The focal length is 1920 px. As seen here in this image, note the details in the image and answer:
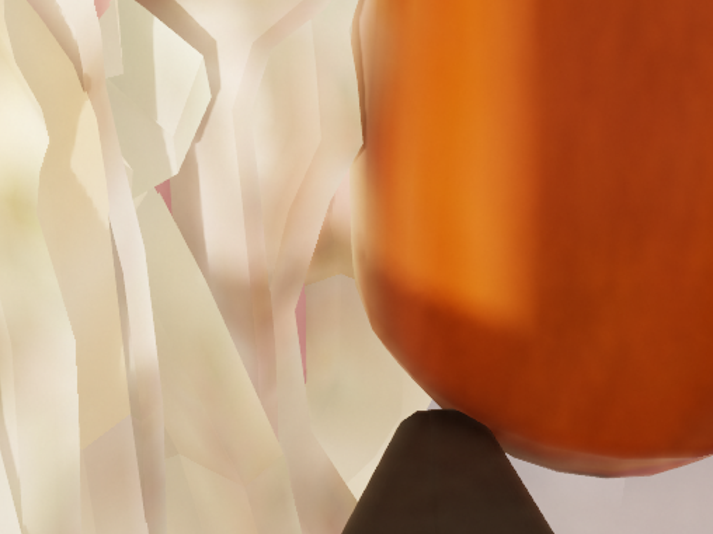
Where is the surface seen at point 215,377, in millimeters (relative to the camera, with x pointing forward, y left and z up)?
(111, 8, -6)

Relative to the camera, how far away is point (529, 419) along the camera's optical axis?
10.7 centimetres

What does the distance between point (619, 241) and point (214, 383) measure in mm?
28

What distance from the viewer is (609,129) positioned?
0.091 metres

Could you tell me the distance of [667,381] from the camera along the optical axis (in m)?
0.101

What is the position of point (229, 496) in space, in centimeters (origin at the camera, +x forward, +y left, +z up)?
(11.3, 0.7, -1.3)

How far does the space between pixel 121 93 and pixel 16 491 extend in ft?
0.076

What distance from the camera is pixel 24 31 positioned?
86 mm

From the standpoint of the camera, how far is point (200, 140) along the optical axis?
10.6cm

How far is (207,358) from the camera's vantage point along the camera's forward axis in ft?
0.364

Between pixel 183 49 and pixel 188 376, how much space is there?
0.068 feet

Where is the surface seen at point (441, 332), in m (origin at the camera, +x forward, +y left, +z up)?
(0.107, -0.005, -0.004)

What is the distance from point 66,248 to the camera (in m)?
0.091

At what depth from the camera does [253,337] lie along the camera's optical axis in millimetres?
111

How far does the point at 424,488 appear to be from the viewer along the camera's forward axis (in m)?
0.100
